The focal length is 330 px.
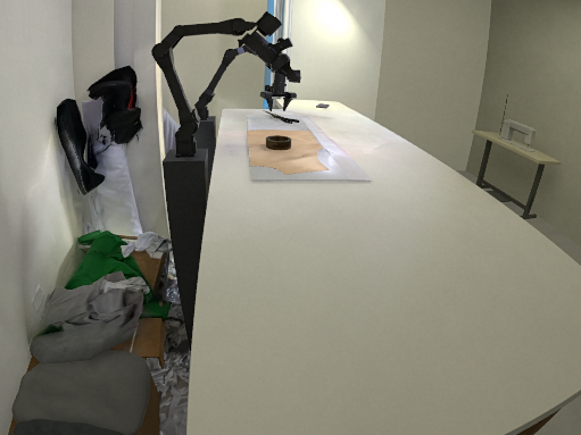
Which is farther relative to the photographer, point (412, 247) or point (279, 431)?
point (412, 247)

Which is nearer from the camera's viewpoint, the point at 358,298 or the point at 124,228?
the point at 358,298

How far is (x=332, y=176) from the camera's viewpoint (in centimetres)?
95.1

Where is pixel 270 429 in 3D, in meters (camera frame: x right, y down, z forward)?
(-0.019, 0.225, 0.301)

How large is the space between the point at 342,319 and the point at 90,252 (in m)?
1.588

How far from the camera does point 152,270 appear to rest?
5.291ft

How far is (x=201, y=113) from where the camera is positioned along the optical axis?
1.576 metres

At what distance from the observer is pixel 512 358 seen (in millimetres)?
382

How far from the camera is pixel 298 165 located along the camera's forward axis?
1016 millimetres

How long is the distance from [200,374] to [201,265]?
225mm

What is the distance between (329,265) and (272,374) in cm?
25.0

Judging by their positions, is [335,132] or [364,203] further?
[335,132]

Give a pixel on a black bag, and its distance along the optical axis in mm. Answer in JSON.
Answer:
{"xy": [116, 116], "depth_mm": 1597}

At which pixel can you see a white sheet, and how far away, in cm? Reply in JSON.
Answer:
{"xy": [334, 152], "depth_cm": 117.0}

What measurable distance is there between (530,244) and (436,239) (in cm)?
27.9

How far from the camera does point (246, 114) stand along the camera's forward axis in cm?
175.6

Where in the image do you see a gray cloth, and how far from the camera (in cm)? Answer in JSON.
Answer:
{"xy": [85, 333], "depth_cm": 107.4}

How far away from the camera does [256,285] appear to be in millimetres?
515

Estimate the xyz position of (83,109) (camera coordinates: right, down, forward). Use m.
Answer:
(-1.197, -0.625, 1.589)

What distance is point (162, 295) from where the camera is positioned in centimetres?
145.7
